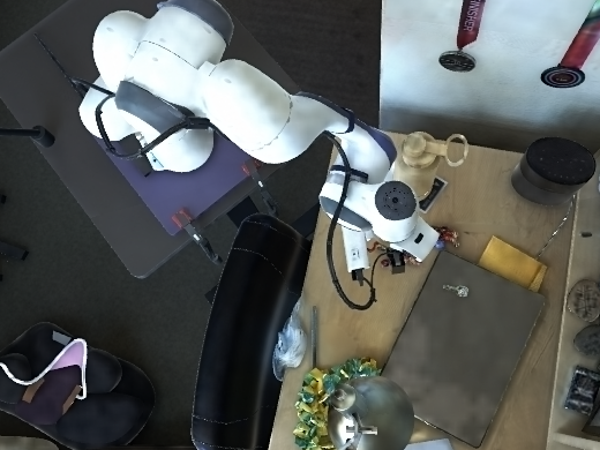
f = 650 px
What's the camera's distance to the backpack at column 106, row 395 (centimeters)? 202
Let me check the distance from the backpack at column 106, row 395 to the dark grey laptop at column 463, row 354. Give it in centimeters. 116
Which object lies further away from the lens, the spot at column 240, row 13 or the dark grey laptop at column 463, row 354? spot at column 240, row 13
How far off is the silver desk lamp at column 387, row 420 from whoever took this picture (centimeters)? 100
